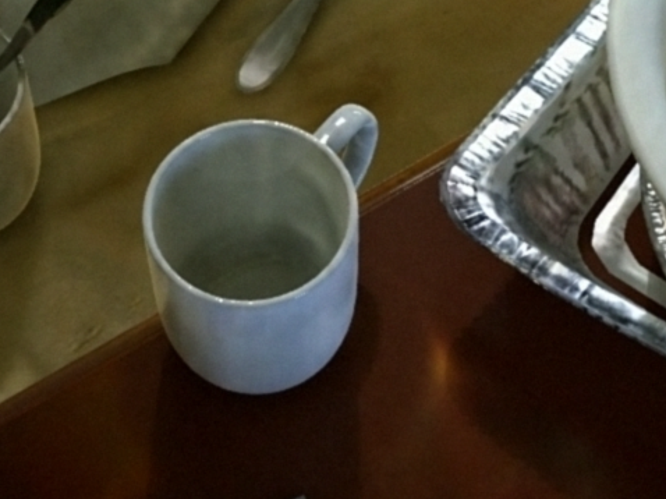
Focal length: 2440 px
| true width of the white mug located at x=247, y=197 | 3 inches |
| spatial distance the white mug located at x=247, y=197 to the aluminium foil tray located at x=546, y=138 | 5 inches |
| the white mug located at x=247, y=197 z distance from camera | 40 inches |
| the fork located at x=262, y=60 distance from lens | 50 inches |
